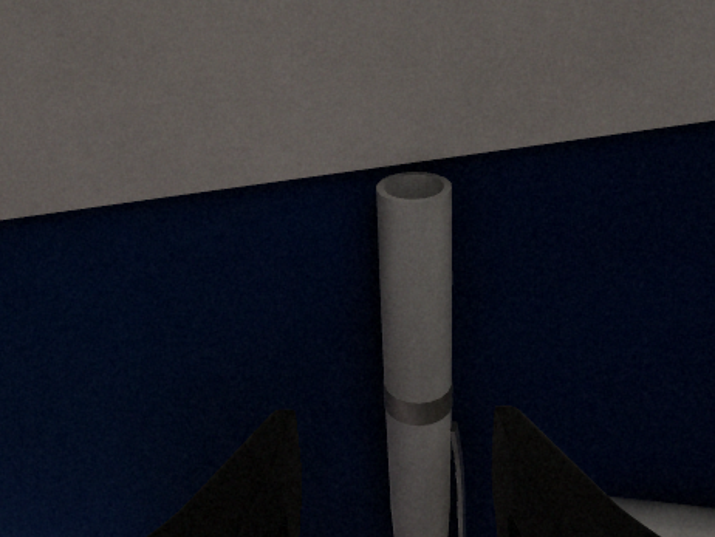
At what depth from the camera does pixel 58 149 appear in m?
0.119

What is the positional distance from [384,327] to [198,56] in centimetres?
5.1

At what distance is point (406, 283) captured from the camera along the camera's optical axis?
117mm

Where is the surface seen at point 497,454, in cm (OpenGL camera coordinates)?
(1.9, -2.6, -10.7)

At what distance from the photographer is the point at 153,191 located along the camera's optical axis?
0.399 ft

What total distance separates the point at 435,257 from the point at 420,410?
2.9 centimetres

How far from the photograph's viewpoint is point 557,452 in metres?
0.091

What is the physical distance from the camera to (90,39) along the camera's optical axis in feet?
0.360

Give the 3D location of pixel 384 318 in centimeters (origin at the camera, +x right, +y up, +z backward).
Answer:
(0.4, -0.8, -12.4)

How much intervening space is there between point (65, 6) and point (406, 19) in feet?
0.160

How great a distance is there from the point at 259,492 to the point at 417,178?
0.184ft

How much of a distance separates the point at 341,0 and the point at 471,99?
0.024m

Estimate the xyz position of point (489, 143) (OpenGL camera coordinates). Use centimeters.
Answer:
(2.0, 1.9, -11.5)

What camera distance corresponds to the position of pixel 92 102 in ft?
0.376

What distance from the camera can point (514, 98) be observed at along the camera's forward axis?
0.365ft

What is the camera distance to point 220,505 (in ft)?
0.261

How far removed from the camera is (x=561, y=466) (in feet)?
0.284
